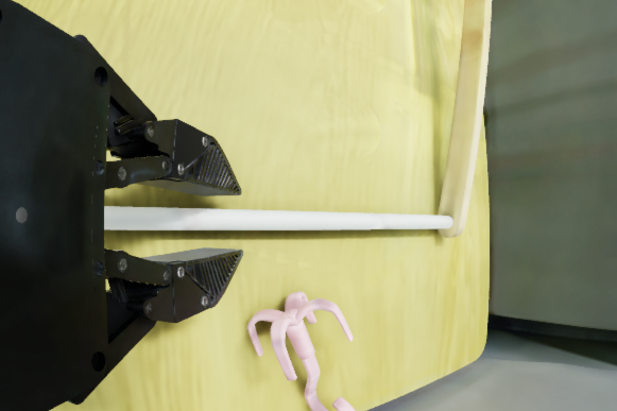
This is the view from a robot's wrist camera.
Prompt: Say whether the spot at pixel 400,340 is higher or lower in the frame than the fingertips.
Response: Lower.

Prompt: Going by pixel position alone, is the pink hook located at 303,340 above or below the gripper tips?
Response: Below.

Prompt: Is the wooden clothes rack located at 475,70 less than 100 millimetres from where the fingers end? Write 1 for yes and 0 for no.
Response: 0

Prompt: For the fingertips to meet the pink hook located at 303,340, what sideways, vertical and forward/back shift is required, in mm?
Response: 44 millimetres right, 75 millimetres down, 20 millimetres forward.

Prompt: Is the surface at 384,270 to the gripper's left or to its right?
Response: Right.

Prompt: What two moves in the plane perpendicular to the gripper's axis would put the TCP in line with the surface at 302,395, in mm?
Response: 33 millimetres right, 135 millimetres down.

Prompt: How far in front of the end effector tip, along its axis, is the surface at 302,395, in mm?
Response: About 54 millimetres.

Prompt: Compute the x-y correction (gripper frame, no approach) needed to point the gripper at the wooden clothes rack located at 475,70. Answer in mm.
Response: 187 millimetres right, 147 millimetres up.

